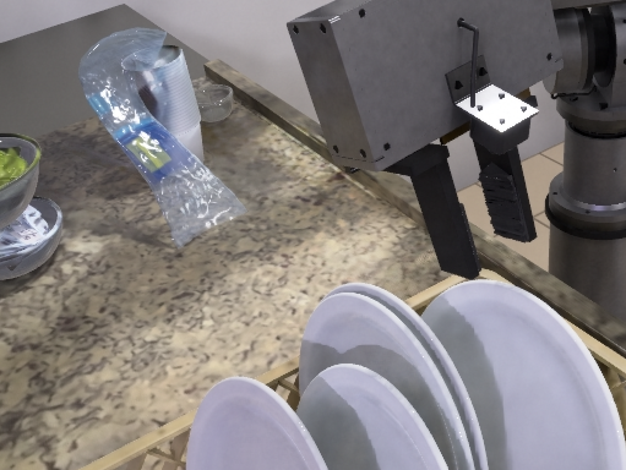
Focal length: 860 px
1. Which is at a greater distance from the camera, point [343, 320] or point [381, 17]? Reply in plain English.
Looking at point [343, 320] and point [381, 17], the one further back is point [343, 320].
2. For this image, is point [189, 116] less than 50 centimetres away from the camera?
no
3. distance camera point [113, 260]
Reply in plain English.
Looking through the camera, point [113, 260] is about 100.3 centimetres away.
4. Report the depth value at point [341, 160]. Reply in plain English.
From the viewpoint of this photo, point [341, 160] is 47.7 centimetres away.
